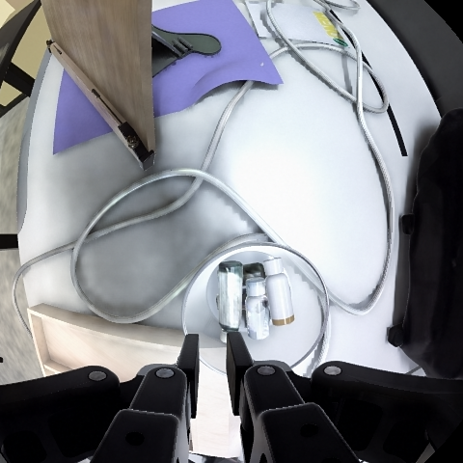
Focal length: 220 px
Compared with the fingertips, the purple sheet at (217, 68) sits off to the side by 1.0 centimetres right.
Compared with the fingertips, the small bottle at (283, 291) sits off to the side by 6.3 centimetres right.
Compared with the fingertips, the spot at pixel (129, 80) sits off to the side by 6.4 centimetres left.
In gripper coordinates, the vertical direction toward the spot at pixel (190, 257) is up.
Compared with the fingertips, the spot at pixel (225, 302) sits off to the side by 1.3 centimetres right.
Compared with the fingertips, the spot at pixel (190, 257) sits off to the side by 2.1 centimetres left.
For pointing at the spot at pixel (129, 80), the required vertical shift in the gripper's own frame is up.
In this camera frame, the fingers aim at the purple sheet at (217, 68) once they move up.
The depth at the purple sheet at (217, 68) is 22.7 centimetres.
